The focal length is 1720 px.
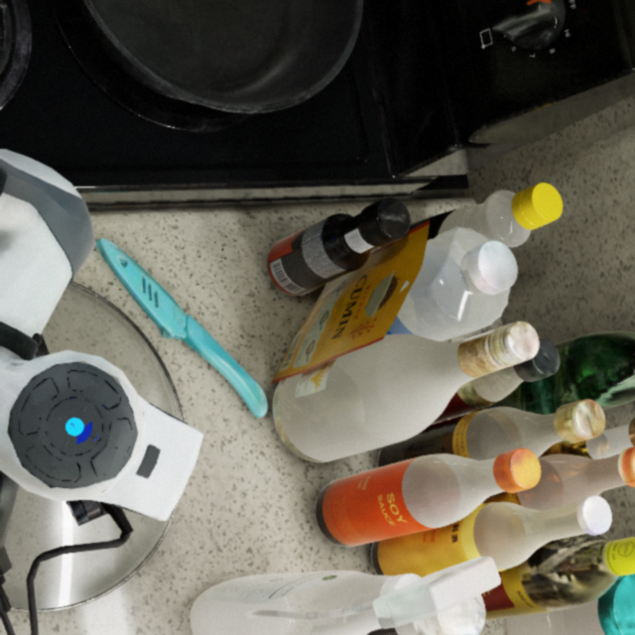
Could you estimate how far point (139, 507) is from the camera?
108.9cm

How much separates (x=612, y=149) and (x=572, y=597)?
1.280 feet

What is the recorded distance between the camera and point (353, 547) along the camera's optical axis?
1.475m

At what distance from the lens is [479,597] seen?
4.467 feet

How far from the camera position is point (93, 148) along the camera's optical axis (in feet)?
4.497

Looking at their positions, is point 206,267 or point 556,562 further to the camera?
point 206,267

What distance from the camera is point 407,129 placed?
150.2 centimetres

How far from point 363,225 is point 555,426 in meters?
0.221

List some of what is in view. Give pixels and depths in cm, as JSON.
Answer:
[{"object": "yellow container", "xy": [374, 287], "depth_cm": 141.7}, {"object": "clear spray bottle", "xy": [252, 603], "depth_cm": 130.0}, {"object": "small dark sauce bottle", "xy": [296, 265], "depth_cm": 145.4}, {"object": "blue knife", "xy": [153, 294], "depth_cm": 141.5}, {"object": "frosted glass bottle", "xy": [323, 413], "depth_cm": 139.4}]

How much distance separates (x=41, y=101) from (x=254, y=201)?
217mm

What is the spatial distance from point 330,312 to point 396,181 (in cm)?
14.5

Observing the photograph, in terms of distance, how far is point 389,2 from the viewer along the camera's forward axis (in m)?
1.510

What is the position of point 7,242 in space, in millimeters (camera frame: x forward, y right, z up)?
(964, -173, 42)

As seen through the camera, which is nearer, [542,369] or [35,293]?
[35,293]

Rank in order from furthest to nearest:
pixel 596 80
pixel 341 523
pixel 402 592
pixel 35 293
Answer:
pixel 341 523
pixel 596 80
pixel 402 592
pixel 35 293

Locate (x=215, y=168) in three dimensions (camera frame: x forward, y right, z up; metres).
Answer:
(1.421, -0.084, 0.123)

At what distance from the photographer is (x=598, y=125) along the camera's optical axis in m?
1.501

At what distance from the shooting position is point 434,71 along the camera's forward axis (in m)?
1.466
